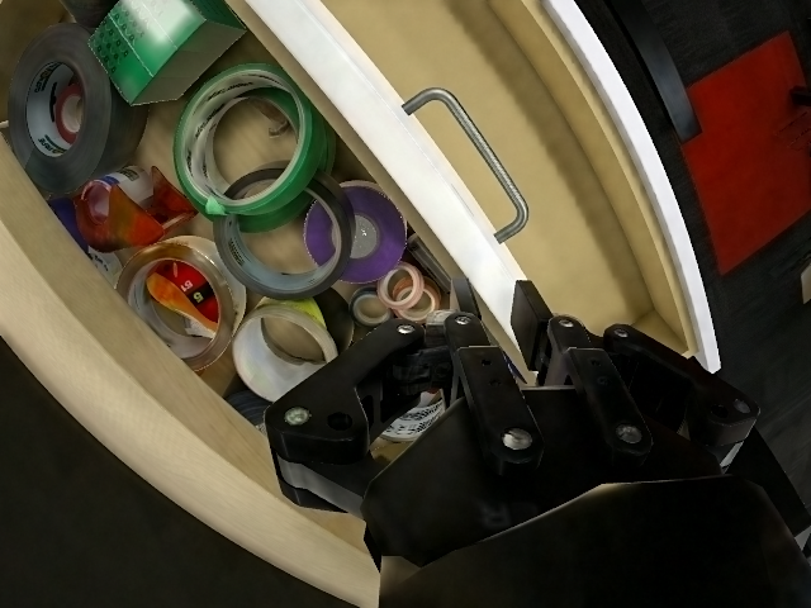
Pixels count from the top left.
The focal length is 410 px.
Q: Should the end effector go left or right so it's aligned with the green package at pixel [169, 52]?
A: Left
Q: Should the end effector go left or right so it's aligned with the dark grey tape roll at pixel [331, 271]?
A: Left
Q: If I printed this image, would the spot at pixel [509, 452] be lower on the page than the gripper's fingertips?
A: Yes
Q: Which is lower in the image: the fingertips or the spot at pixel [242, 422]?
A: The spot at pixel [242, 422]
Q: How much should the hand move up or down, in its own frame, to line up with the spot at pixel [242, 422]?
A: 0.093 m down
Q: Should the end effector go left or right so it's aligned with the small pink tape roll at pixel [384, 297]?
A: Left
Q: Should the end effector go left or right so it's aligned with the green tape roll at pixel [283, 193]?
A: Left
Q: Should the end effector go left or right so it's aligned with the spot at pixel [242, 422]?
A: Left
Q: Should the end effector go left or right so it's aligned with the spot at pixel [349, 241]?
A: Left
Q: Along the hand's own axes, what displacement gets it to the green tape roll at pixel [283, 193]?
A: 0.105 m to the left, then 0.037 m up, then 0.058 m forward
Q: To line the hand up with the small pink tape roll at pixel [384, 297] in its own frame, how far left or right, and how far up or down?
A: 0.055 m to the left, then 0.053 m down
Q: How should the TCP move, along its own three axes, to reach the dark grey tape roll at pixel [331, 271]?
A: 0.088 m to the left, then 0.022 m down, then 0.090 m forward
